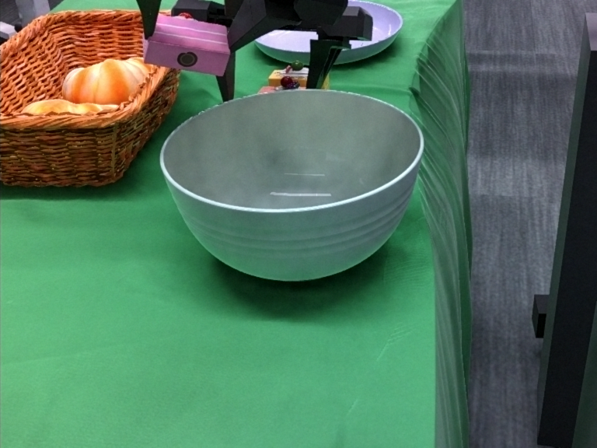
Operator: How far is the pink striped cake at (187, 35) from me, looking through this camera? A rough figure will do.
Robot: 62 cm
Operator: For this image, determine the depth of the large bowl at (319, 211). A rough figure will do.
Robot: 53 cm
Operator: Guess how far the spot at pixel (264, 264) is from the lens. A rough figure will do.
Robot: 57 cm
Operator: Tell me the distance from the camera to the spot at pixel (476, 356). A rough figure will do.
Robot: 156 cm
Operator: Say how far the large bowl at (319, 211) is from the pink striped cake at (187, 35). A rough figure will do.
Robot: 19 cm
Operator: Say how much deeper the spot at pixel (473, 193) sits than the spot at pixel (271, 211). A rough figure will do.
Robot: 153 cm
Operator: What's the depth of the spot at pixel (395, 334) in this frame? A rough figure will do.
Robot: 57 cm
